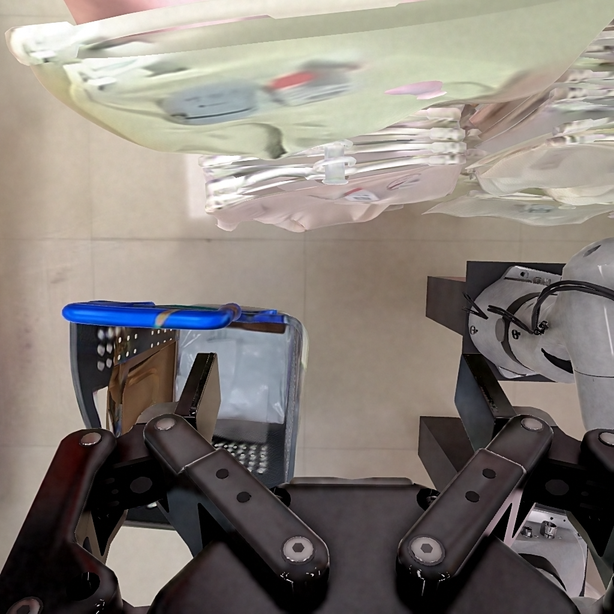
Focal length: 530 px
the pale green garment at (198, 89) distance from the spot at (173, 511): 8.7 inches.
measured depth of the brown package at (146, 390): 44.7 inches.
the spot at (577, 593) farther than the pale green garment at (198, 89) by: 22.2 inches.
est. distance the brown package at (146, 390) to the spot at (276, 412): 15.4 inches.
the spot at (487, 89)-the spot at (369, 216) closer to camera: The spot at (487, 89).
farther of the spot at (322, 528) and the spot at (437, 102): The spot at (437, 102).
